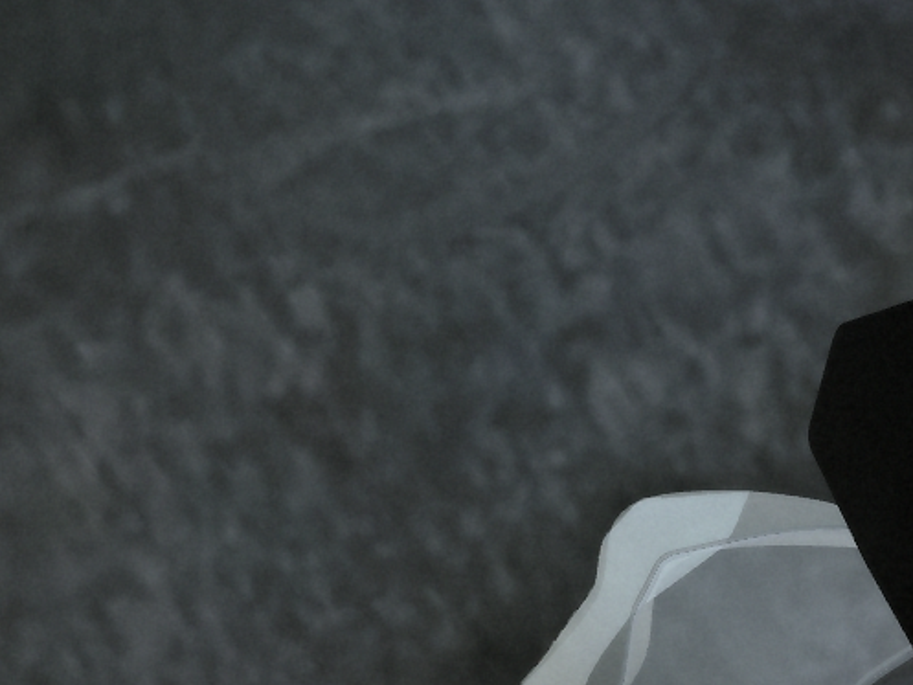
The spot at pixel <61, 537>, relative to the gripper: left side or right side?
Left!
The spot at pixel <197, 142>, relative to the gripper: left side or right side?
Left!
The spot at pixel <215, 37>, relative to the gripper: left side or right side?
Left!
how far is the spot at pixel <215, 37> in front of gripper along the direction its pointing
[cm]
Still 5.9 centimeters.
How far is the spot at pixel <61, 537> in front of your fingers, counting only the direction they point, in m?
Roughly 0.032 meters ahead of the tips.
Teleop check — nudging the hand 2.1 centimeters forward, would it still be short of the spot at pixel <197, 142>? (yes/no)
yes
